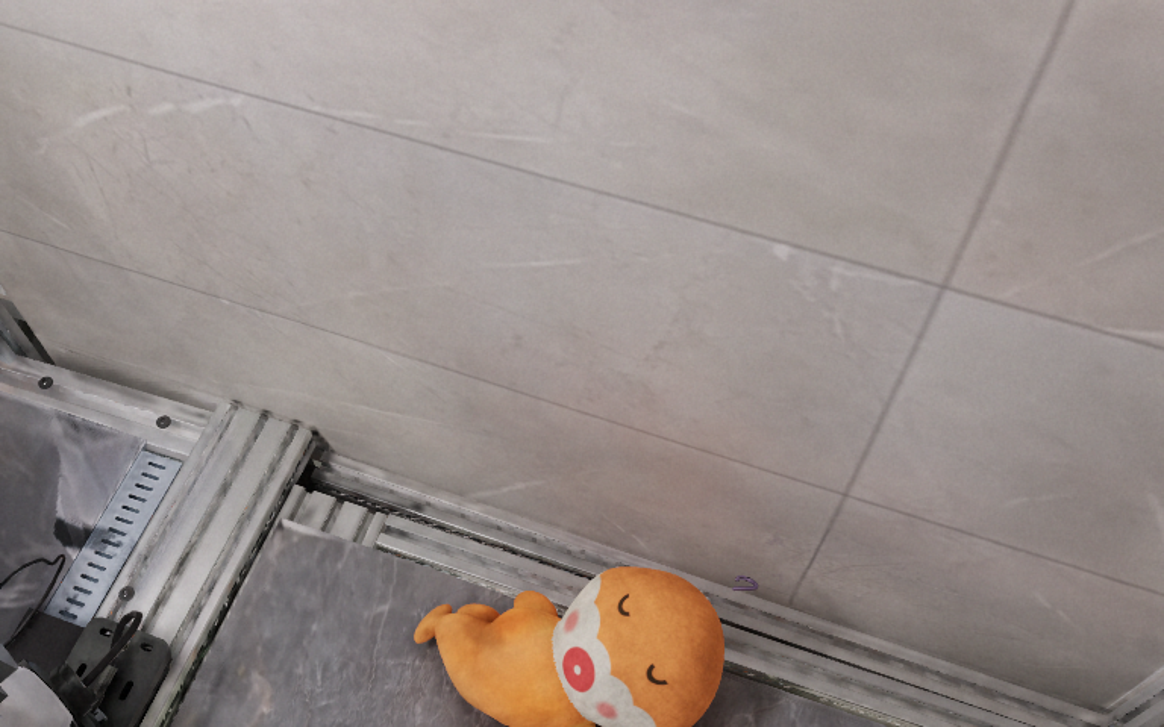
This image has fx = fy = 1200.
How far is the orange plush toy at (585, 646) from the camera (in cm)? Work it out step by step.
True size ≈ 21.8 cm
Opposite edges: (438, 646), (724, 646)
Size in pixels = 724 - 438 = 286 px
Depth = focal length * true size / size in pixels = 1200 * 21.8 / 286 = 91.5 cm
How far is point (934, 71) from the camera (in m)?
0.511
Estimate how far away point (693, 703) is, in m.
0.869
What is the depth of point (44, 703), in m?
0.742
